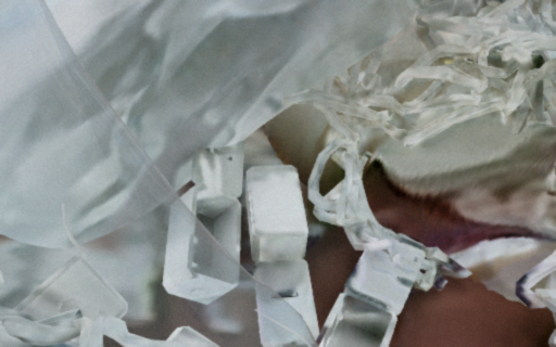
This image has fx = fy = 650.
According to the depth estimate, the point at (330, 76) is 0.18 m from the camera.
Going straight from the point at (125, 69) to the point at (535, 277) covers 0.11 m.
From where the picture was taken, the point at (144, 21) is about 0.12 m away.
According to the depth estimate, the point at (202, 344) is 0.09 m from the camera.
